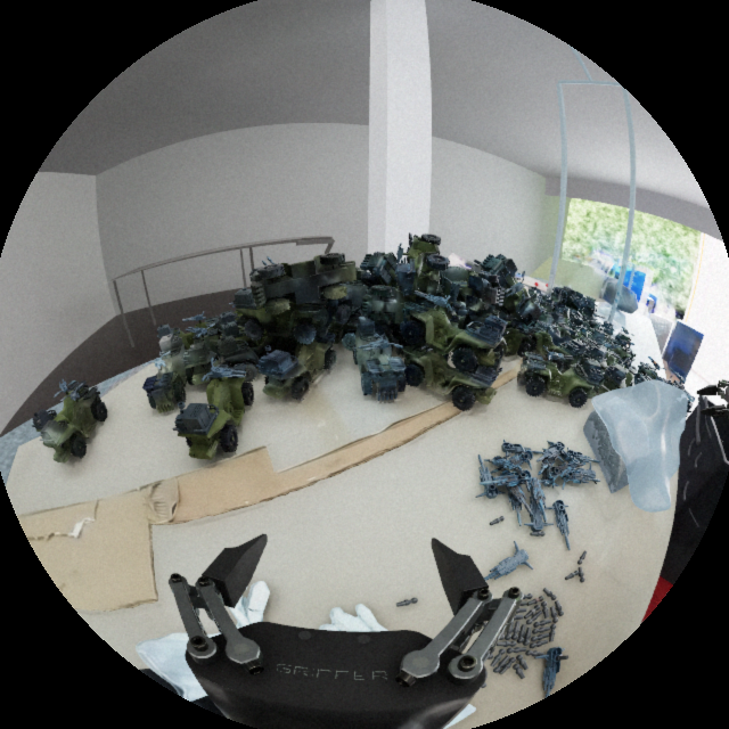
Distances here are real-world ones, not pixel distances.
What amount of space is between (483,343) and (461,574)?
36.4 cm

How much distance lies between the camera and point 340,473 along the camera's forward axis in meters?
0.342

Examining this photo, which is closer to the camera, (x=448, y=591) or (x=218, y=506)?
(x=448, y=591)

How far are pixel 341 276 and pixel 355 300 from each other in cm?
16.7

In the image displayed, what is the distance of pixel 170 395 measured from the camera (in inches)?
16.90

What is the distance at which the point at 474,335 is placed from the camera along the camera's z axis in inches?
15.88

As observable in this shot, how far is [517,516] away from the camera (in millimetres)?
261

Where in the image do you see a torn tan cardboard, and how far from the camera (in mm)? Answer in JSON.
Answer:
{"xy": [240, 476], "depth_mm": 322}

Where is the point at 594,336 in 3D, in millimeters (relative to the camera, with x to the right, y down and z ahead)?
(750, -91, 620)

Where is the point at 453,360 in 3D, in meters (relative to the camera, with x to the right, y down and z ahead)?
(0.154, -0.007, 0.434)

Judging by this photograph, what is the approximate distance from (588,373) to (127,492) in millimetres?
891

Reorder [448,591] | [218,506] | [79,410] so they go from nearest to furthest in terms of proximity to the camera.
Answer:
[448,591] → [218,506] → [79,410]

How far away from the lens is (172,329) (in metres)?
0.607

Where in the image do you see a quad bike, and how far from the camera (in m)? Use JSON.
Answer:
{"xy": [264, 291], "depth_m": 0.410}

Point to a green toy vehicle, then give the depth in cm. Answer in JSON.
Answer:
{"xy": [219, 424], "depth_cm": 33.0}

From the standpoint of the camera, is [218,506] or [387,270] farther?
[387,270]

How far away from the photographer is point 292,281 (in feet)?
1.384

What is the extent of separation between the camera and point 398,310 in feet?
1.801

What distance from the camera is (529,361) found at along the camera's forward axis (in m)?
0.485

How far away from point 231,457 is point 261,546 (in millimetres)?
271
